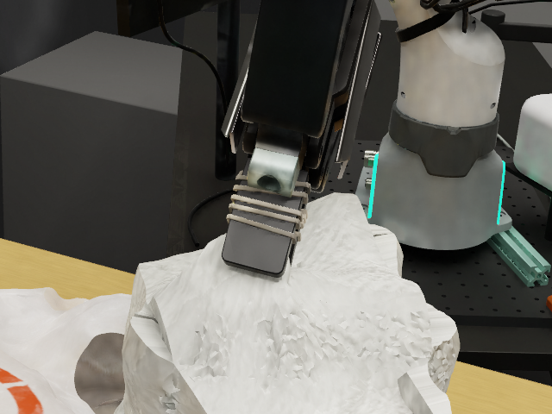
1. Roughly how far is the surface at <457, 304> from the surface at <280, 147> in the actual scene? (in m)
0.88 meters
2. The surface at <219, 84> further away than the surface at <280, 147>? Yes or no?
yes
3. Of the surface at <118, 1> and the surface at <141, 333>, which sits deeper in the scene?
the surface at <118, 1>
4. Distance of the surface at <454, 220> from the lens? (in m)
1.28 meters
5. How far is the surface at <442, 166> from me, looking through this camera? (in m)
1.25 meters
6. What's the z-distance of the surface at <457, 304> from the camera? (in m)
1.24 meters
